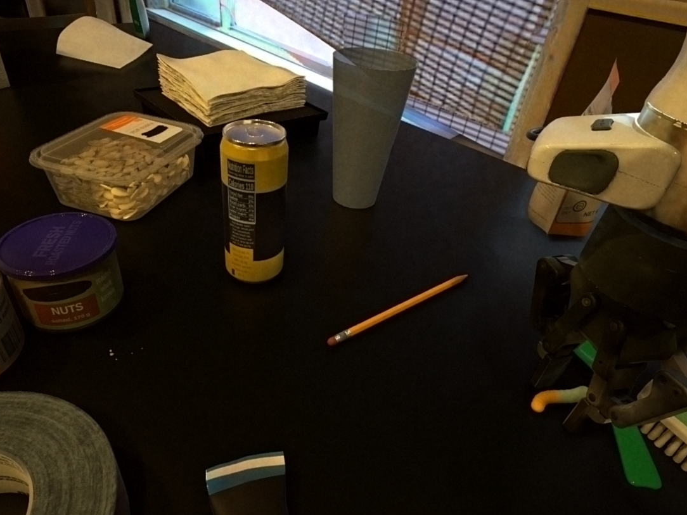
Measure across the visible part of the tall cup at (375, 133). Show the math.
True size ≈ 17.7 cm
Opposite edges: (375, 48), (375, 200)
Apparent size = 200 - 48 = 152 px
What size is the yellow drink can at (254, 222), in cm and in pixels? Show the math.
True size ≈ 15.0 cm
Opposite edges: (254, 119), (254, 283)
Apparent size = 283 - 119 = 164 px
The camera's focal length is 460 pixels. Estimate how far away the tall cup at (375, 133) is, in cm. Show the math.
Distance = focal length · true size / apparent size = 460 · 17.7 / 152 = 53.6 cm
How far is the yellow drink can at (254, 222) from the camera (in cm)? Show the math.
Distance = focal length · true size / apparent size = 460 · 15.0 / 164 = 42.1 cm
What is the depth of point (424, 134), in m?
0.805
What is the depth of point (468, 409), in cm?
35.7
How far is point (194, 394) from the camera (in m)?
0.346
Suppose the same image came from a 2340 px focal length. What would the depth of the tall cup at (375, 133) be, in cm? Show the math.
Distance = focal length · true size / apparent size = 2340 · 17.7 / 152 = 272.5 cm
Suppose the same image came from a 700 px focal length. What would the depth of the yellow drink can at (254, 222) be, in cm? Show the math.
Distance = focal length · true size / apparent size = 700 · 15.0 / 164 = 64.0 cm
